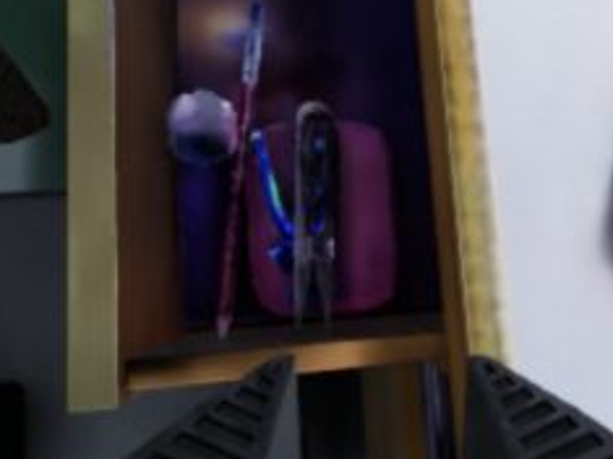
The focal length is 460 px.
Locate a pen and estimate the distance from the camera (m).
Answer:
[225, 269], 0.264 m

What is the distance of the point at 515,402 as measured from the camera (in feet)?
0.26

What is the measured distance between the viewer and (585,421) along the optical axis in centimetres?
7.3

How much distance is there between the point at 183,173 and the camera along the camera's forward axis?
11.03 inches

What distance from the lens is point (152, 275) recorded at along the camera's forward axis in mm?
236

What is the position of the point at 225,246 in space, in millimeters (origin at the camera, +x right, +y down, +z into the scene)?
(-42, 10, 267)

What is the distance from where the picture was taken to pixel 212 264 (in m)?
0.27

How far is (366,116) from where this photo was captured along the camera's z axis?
0.29 metres

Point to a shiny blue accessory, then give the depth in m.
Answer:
(277, 259), 0.233 m

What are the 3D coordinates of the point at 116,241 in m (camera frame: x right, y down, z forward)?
(-0.070, 0.005, 0.189)

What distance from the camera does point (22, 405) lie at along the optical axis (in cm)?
53.7

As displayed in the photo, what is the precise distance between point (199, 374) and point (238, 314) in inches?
3.20

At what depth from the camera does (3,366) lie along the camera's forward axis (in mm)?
548

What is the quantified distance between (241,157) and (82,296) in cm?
12.0
